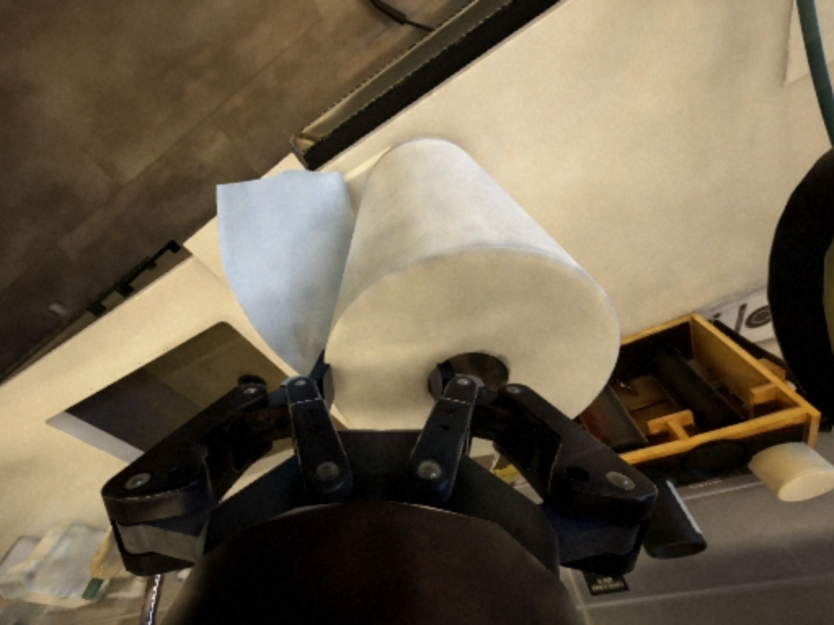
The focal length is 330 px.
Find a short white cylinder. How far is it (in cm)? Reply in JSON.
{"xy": [802, 480], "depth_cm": 37.5}
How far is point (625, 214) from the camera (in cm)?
42.1
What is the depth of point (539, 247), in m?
0.128
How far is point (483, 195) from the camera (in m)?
0.179
